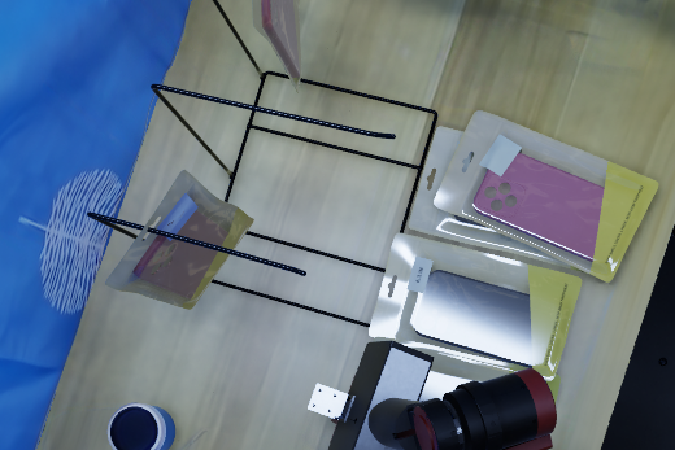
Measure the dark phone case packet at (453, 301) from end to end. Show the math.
Physical span ≈ 21.0 cm
Edges: (381, 283), (568, 330)
Span in pixels = sqrt((568 - 381)^2 + (330 - 283)^2) = 193 px
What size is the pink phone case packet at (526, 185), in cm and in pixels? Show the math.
Physical span ≈ 21.2 cm
Edges: (454, 154), (634, 232)
Span in pixels = sqrt((634 - 454)^2 + (232 - 154)^2) = 196 px
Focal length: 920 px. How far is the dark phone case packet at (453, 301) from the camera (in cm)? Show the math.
Distance = focal length * physical span / span in pixels = 920 * 21.0 / 193 = 100.1 cm
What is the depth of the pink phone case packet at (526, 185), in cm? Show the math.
Distance = focal length * physical span / span in pixels = 920 * 21.2 / 196 = 99.5 cm
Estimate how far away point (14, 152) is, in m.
0.87
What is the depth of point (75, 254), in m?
1.04
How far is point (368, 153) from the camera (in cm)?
105.4
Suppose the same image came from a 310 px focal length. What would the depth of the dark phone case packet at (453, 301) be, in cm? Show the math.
Distance = focal length * physical span / span in pixels = 310 * 21.0 / 193 = 33.7 cm
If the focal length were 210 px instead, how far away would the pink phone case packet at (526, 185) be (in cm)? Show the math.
Distance = focal length * physical span / span in pixels = 210 * 21.2 / 196 = 22.7 cm
